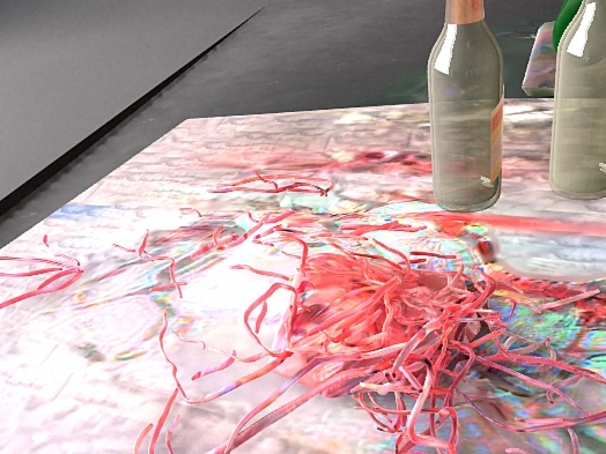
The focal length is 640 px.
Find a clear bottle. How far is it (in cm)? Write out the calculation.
Position in the image: (474, 173)
Opposite edges: (429, 95), (503, 95)
Apparent size = 503 - 429 = 74 px
True size ≈ 7.2 cm
Distance = focal length * true size / apparent size = 640 * 7.2 / 74 = 62.3 cm
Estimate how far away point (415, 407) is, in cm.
40.6
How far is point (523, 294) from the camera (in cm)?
55.8
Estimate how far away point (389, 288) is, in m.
0.510
